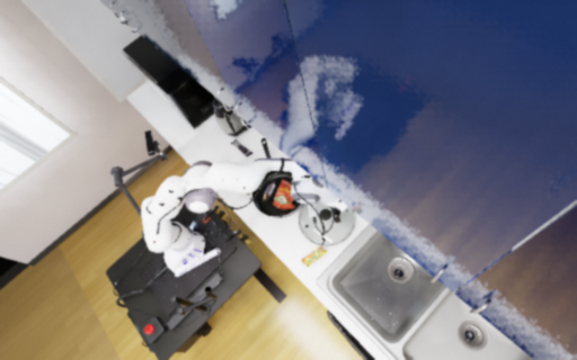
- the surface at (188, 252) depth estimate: 1.64 m
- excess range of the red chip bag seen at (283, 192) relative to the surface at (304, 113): 0.93 m
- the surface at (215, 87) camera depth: 1.27 m
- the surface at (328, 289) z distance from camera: 1.51 m
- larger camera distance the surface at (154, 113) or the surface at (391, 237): the surface at (154, 113)
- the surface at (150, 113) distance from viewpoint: 2.24 m
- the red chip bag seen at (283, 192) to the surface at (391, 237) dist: 0.82 m
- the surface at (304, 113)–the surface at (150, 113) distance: 1.76 m
